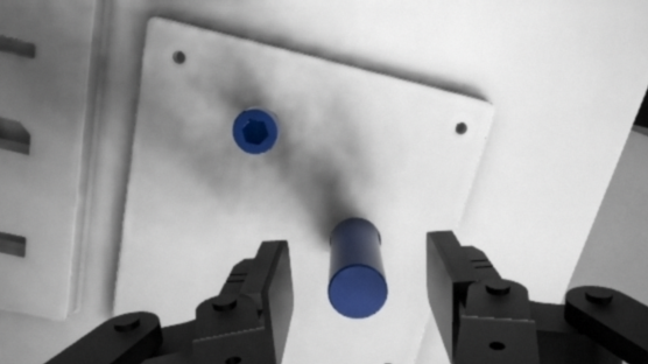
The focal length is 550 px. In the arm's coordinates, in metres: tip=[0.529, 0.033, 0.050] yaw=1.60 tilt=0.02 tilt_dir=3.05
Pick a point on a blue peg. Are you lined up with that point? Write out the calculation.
Blue peg: at (357, 242)
Spot straight below the gripper: (356, 229)
Error right in the image ≈ 0.000 m
Error up in the image ≈ 0.006 m (measured in the arm's xy plane; from this camera angle, the point appears below the landing spot)
Image right, in the arm's axes = (cos(yaw), sin(yaw)) = (cos(1.60), sin(1.60)) = (-0.029, 1.000)
Image up, in the arm's axes = (-sin(yaw), cos(yaw)) = (-1.000, -0.029)
Move = error right × image right + error up × image up = 0.000 × (-0.029, 1.000) + 0.006 × (-1.000, -0.029) = (-0.006, 0.000) m
Goal = tip + move = (0.529, 0.033) + (-0.006, 0.000) = (0.523, 0.033) m
Length of the move = √((-0.006)² + 0.000²) = 0.006 m
Lined up (within 0.02 m)? 0.006 < 0.02, so yes
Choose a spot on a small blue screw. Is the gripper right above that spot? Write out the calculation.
Small blue screw: at (254, 123)
Spot straight below the gripper: (356, 229)
Error right in the image ≈ -0.028 m
Error up in the image ≈ 0.042 m
Image right, in the arm's axes = (cos(yaw), sin(yaw)) = (cos(1.60), sin(1.60)) = (-0.029, 1.000)
Image up, in the arm's axes = (-sin(yaw), cos(yaw)) = (-1.000, -0.029)
Move = error right × image right + error up × image up = -0.028 × (-0.029, 1.000) + 0.042 × (-1.000, -0.029) = (-0.041, -0.029) m
Goal = tip + move = (0.529, 0.033) + (-0.041, -0.029) = (0.488, 0.004) m
Length of the move = √((-0.041)² + (-0.029)²) = 0.050 m
Lined up (within 0.02 m)? 0.050 ≥ 0.02, so no
